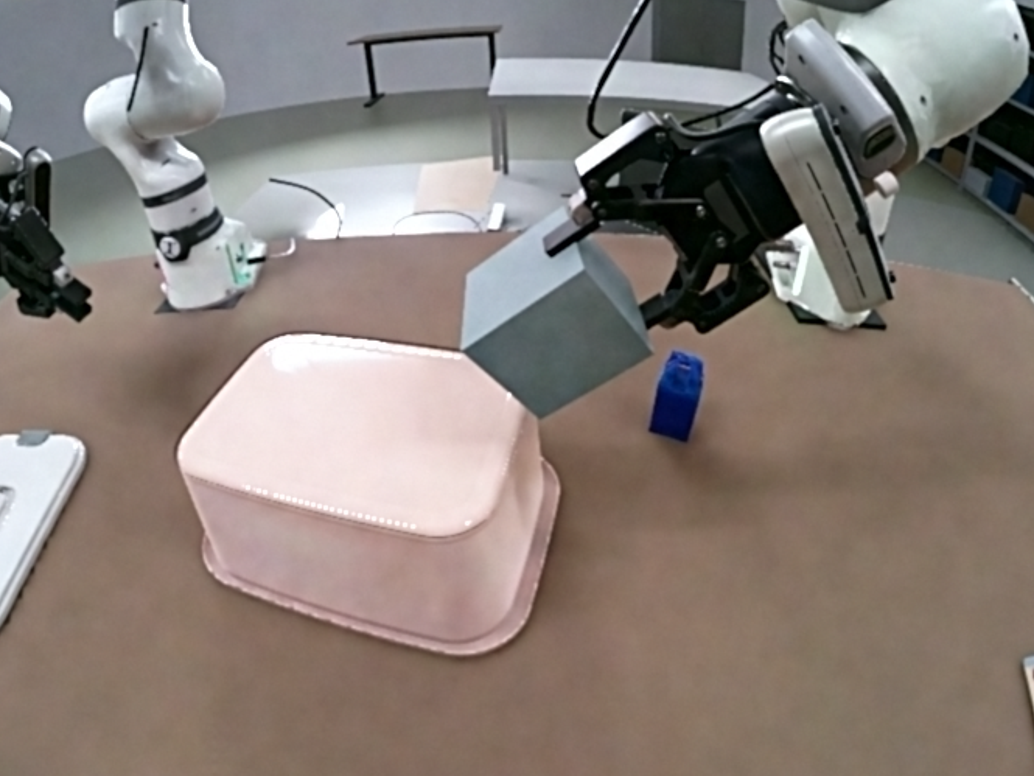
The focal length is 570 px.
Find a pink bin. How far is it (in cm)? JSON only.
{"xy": [367, 540], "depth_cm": 38.0}
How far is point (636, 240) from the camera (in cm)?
94.3
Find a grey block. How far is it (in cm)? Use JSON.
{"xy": [517, 313], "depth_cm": 32.0}
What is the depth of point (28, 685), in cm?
40.7
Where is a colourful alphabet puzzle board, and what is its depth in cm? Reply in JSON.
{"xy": [1027, 667], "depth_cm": 29.6}
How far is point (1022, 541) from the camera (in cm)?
39.9
